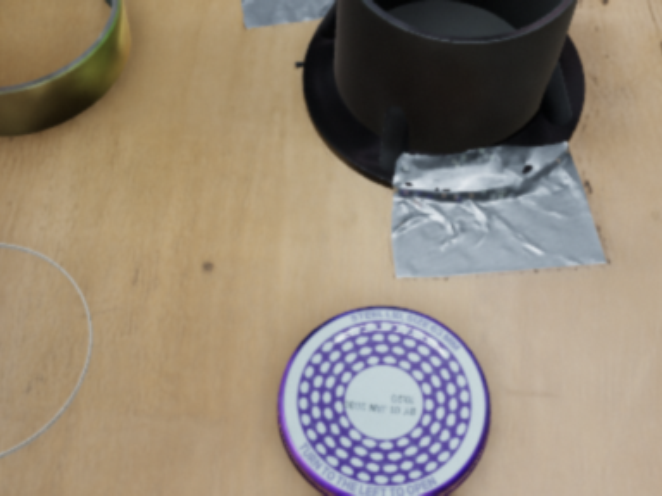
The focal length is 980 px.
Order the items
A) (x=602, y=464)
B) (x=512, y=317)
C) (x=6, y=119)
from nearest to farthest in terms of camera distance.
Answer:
(x=602, y=464), (x=512, y=317), (x=6, y=119)

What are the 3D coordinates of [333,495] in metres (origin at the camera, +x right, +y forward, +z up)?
(0.001, 0.293, -0.074)

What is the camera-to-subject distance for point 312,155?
0.358 metres

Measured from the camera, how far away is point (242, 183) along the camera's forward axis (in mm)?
352

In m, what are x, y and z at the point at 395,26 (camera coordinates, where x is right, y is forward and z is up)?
(0.020, 0.301, 0.068)

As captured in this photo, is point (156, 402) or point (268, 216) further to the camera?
point (268, 216)

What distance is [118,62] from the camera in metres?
0.370

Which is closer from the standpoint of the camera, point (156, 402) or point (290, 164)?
point (156, 402)

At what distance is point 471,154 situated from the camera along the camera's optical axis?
1.132 ft

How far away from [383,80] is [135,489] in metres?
0.153

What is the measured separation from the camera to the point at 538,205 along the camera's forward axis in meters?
0.347

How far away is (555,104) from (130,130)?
0.155 metres

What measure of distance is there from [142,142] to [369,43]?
0.097 meters

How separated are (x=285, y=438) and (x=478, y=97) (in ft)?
0.412

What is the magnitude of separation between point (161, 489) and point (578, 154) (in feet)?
0.615

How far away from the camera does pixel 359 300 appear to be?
1.082ft

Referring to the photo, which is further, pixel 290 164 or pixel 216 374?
pixel 290 164

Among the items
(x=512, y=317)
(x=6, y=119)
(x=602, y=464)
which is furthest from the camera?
(x=6, y=119)

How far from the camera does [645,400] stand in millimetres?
312

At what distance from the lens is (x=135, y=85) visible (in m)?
0.374

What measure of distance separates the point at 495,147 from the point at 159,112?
4.93 inches

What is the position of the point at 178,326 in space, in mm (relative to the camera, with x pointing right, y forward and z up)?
(-51, 325, -26)

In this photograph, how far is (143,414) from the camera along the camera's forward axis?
1.020 feet
